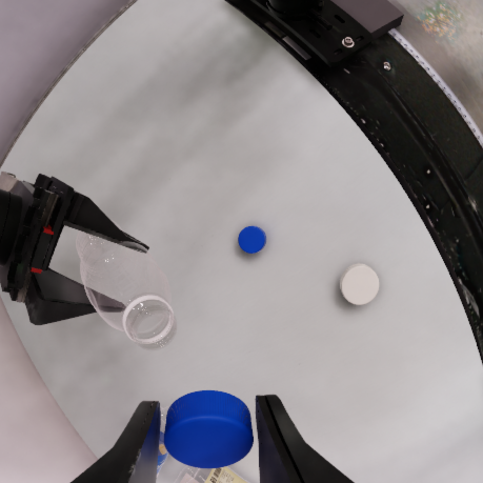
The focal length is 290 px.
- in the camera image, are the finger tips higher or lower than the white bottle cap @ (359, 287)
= lower
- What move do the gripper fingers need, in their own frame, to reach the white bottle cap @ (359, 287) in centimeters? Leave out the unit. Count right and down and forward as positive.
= 15.7, -2.2, 18.3
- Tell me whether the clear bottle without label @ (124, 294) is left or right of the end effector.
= left
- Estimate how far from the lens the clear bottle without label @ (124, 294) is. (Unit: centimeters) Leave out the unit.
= 16.5
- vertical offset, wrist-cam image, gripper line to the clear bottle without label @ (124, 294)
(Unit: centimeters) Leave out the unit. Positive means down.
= -3.9
